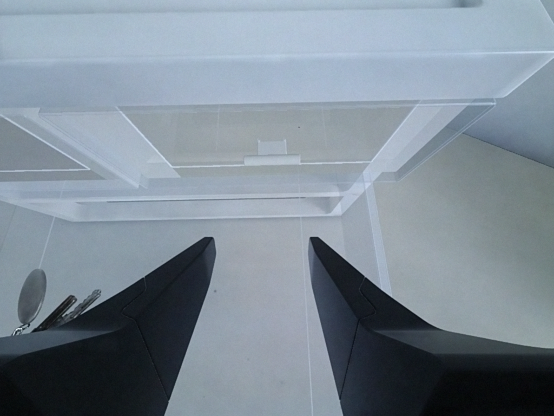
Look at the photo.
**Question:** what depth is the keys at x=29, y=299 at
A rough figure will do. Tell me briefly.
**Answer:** The camera is separated from the keys at x=29, y=299 by 7 inches.

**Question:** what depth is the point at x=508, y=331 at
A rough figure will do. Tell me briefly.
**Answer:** The camera is separated from the point at x=508, y=331 by 10 inches.

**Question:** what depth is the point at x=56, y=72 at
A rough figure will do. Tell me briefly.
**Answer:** The camera is separated from the point at x=56, y=72 by 3 inches.

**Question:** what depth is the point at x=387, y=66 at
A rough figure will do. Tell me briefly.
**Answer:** The camera is separated from the point at x=387, y=66 by 3 inches.

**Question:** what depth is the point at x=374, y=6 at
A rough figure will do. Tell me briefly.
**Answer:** The camera is separated from the point at x=374, y=6 by 3 inches.

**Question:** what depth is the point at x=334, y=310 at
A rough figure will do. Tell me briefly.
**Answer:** The camera is separated from the point at x=334, y=310 by 3 inches.

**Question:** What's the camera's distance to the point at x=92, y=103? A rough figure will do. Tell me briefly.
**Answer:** The camera sees the point at x=92, y=103 at a depth of 3 inches.

